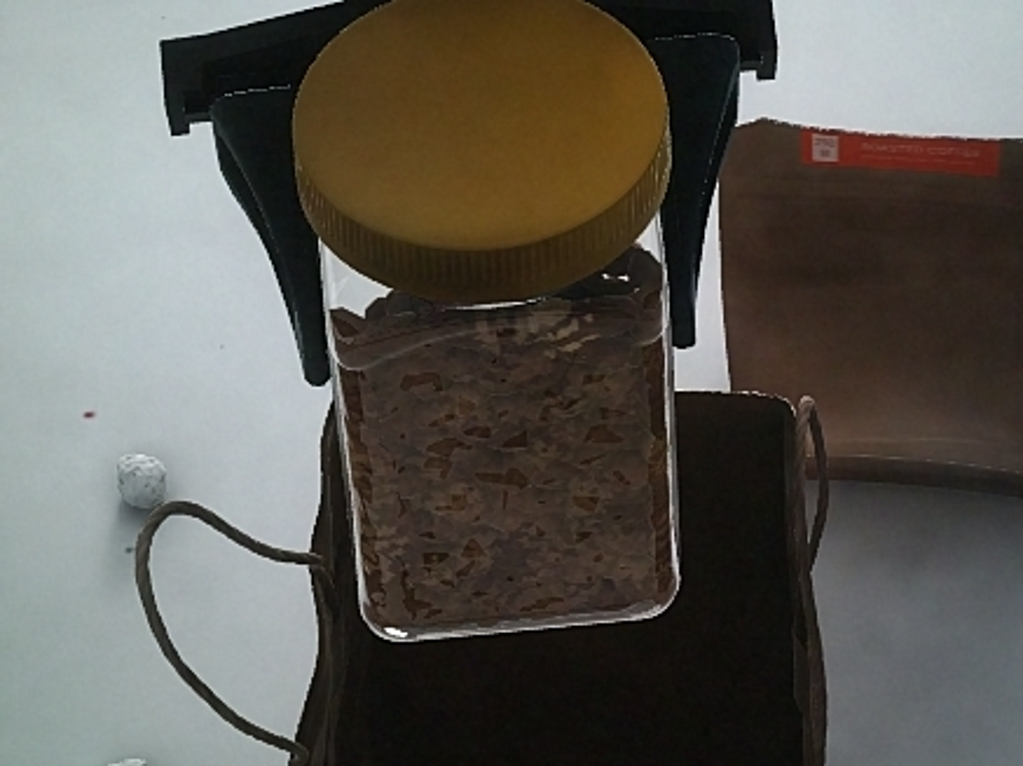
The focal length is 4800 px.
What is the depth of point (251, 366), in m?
1.697
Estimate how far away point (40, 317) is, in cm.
171.5
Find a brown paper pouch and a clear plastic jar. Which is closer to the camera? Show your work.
Brown paper pouch: at (963, 272), depth ≈ 155.4 cm
Clear plastic jar: at (481, 92), depth ≈ 116.8 cm
Compare the depths: 116.8 < 155.4
Closer: clear plastic jar
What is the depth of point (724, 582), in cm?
140.3
